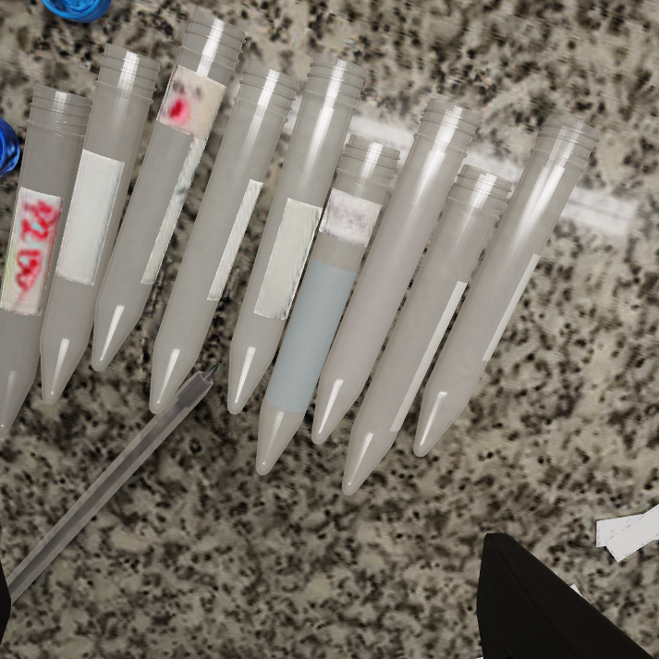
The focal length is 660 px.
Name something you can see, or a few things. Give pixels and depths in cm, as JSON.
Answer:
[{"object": "translucent plastic tube", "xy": [453, 252], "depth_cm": 20.6}]

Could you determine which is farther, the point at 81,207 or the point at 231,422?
the point at 231,422

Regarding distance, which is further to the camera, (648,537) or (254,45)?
(648,537)

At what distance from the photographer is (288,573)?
25.2 cm

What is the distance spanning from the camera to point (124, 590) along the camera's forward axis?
255 mm

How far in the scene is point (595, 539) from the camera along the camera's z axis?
0.247 meters

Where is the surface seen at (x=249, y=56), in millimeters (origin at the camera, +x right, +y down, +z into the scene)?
(-25, -86, 209)

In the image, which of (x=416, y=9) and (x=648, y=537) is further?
(x=648, y=537)

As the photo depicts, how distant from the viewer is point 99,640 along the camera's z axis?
26.0cm

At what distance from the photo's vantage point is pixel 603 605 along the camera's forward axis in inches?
9.98

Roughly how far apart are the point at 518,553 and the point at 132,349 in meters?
0.178

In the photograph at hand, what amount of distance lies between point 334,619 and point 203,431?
0.298 feet

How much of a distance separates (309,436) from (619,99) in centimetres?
15.2

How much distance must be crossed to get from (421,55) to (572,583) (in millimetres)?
197

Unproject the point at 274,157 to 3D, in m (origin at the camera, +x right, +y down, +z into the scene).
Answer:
(-0.018, -0.056, 0.216)

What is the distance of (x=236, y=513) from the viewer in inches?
9.70

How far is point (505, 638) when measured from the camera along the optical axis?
0.078m

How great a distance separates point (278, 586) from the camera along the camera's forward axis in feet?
0.832
